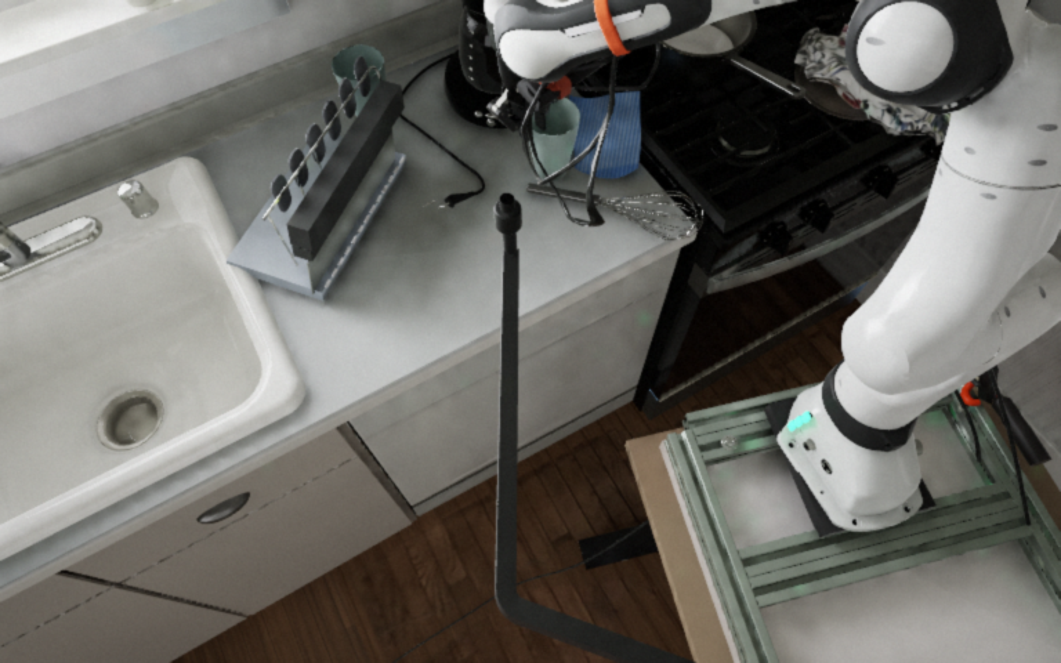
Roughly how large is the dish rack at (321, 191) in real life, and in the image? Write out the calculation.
Real span ≈ 37.4 cm
Edge pixels: (272, 282), (392, 83)
Span in pixels = √((392 − 272)² + (282 − 83)²) = 232 px
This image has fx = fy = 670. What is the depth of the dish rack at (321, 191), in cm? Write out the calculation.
Depth = focal length × real span ÷ span in pixels = 670 × 37.4 ÷ 232 = 108.0 cm
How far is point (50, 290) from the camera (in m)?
1.099
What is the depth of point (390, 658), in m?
1.641
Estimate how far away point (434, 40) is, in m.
1.321
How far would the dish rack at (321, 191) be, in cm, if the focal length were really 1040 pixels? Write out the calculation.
Depth = focal length × real span ÷ span in pixels = 1040 × 37.4 ÷ 232 = 167.7 cm
